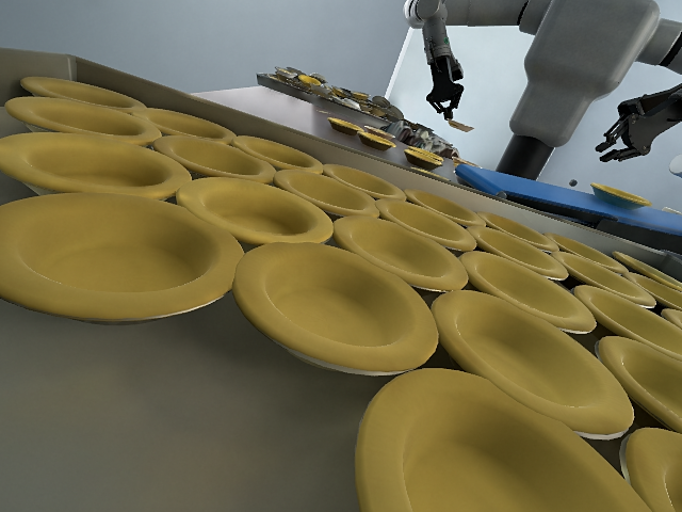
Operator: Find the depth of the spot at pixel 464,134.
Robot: It's about 79.3 inches away.
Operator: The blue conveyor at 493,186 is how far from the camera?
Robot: The depth is 16.3 inches.
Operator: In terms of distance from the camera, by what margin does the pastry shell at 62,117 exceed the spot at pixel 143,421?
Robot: Around 5.5 inches, I think.
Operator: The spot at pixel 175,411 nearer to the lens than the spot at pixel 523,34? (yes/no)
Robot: Yes
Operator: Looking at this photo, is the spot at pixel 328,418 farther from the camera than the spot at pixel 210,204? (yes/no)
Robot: No
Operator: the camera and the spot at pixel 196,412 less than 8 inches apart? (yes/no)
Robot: Yes
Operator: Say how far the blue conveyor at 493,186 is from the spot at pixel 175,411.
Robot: 16.1 inches or so.
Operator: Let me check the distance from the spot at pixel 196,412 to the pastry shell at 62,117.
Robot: Just about 9.0 inches.
